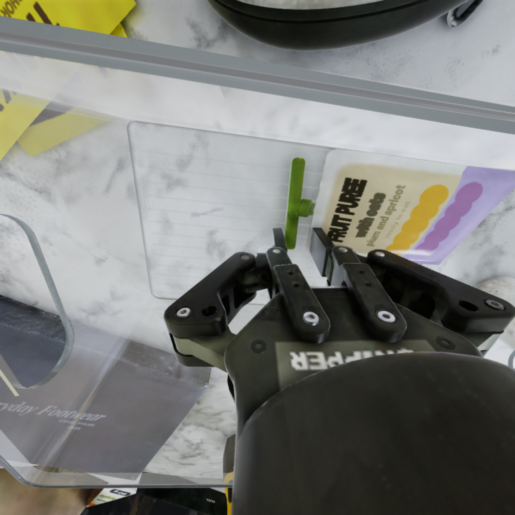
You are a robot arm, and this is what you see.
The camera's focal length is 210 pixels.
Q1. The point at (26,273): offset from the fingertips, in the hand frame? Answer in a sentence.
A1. My fingers reach the point at (26,273) once I move 234 millimeters left, 34 millimeters down and 6 millimeters forward.

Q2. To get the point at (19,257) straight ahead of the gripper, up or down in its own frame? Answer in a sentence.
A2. In the gripper's frame, pointing straight at the point at (19,257) requires the gripper to move down.

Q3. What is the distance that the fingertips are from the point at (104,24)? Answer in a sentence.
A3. The gap between the jaw tips and the point at (104,24) is about 166 millimeters.

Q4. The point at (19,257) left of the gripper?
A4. yes

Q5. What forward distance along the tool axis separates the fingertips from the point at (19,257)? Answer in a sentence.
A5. The gripper's remaining advance to be level with the point at (19,257) is 6 millimeters.

